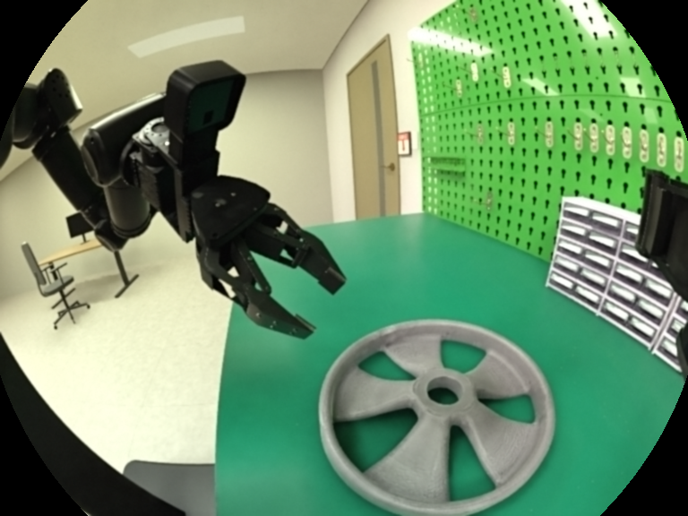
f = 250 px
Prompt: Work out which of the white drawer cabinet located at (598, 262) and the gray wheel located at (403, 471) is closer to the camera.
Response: The gray wheel

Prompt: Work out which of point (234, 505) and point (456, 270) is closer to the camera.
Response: Point (234, 505)

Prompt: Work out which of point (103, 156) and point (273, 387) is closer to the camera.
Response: Point (103, 156)

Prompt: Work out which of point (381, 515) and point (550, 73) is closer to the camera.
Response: Point (381, 515)

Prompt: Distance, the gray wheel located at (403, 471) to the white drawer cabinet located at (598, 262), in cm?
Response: 53 cm

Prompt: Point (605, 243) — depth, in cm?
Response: 31 cm

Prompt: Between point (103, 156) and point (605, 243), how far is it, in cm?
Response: 79 cm

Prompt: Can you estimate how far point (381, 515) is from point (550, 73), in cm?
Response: 97 cm

